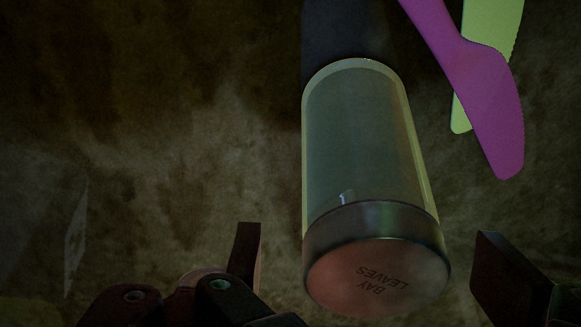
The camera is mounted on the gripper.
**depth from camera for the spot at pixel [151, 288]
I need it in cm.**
It's 11.3 centimeters away.

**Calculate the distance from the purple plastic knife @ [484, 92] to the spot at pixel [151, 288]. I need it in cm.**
15.4 centimeters

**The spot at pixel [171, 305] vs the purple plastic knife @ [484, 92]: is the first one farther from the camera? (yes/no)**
No.

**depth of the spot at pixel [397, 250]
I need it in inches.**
The spot at pixel [397, 250] sits about 5.5 inches away.

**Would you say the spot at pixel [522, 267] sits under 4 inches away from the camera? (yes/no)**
No.

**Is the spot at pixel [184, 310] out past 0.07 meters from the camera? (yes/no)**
Yes.

